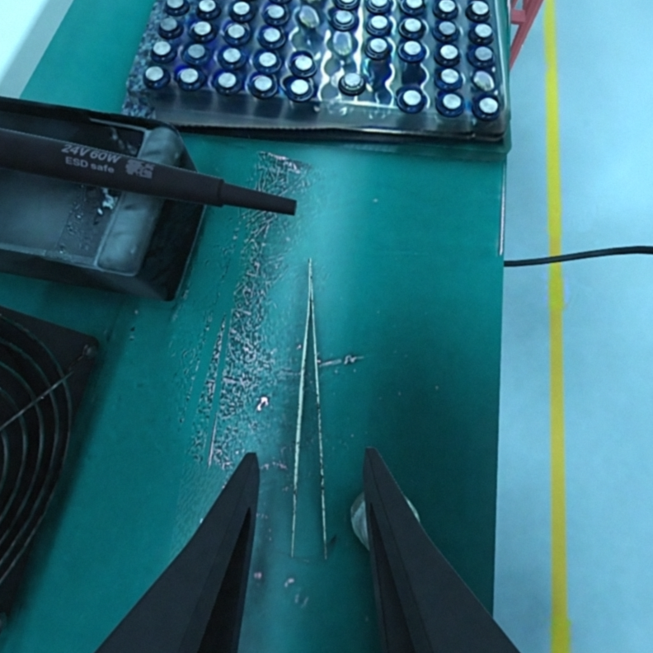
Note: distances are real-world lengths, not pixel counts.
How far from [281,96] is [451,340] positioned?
0.537ft

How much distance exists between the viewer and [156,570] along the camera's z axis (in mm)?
123

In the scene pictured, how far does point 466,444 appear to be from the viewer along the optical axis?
0.461 feet

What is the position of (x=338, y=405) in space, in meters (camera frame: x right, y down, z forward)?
(0.005, 0.037, 0.143)

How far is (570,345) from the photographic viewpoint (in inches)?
36.68

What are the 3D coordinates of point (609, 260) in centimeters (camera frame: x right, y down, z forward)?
(90.1, -20.8, 101.3)

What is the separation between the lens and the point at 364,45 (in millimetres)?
187

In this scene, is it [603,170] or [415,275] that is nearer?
[415,275]

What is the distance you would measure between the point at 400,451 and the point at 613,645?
44.16 inches

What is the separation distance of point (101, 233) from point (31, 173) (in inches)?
1.23

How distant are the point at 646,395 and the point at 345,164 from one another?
3.893ft

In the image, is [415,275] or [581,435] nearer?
[415,275]

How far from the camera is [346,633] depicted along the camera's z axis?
0.12 metres

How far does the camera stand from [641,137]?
1.15 meters

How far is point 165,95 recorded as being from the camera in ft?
0.57

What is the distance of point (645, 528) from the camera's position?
80.6cm

